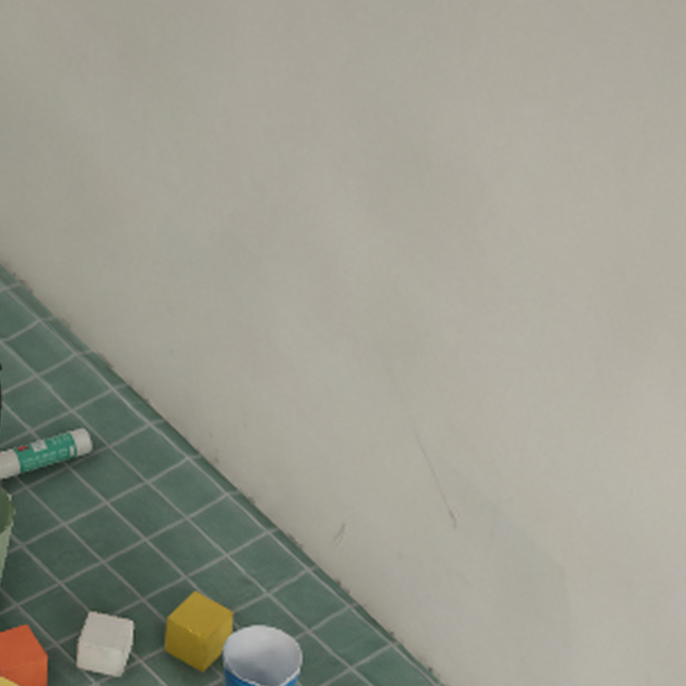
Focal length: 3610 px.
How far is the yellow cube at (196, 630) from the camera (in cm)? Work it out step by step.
Real size ~ 4.8 cm
Edges: (180, 659), (213, 600)
Size in the image = sqrt((213 - 180)**2 + (659 - 600)**2) = 68 px
Distance = focal length * real size / size in the image = 3610 * 4.8 / 68 = 254.8 cm
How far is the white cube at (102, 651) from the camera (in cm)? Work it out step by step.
Real size ~ 4.1 cm
Edges: (98, 672), (111, 616)
Size in the image = sqrt((111 - 98)**2 + (672 - 616)**2) = 57 px
Distance = focal length * real size / size in the image = 3610 * 4.1 / 57 = 259.7 cm
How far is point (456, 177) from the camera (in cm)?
232.9
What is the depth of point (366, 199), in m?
2.426
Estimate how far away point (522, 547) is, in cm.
243.3
